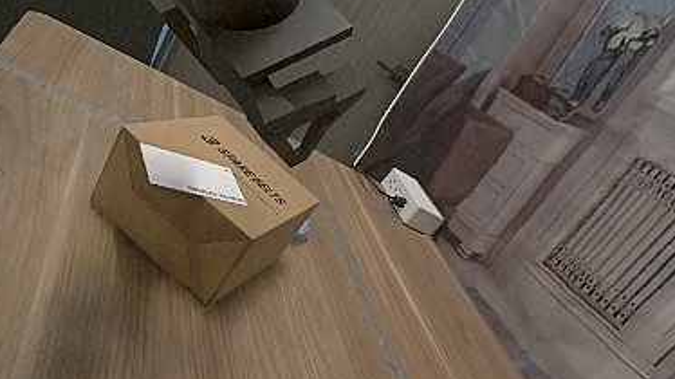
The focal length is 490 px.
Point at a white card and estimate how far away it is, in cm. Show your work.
Position in the image: (168, 170)
Endpoints: (144, 162), (239, 190)
Span in the image = sqrt((239 - 144)^2 + (190 - 162)^2) = 99 px
Real span ≈ 8.7 cm
Depth = focal length * real span / span in the image = 490 * 8.7 / 99 = 43.1 cm
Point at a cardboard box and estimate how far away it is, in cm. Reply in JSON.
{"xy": [181, 226], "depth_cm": 41.7}
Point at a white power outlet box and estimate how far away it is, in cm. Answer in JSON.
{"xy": [417, 210], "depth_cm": 88.6}
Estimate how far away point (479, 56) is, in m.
0.983
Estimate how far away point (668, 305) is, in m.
0.577
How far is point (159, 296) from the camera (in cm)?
41.2
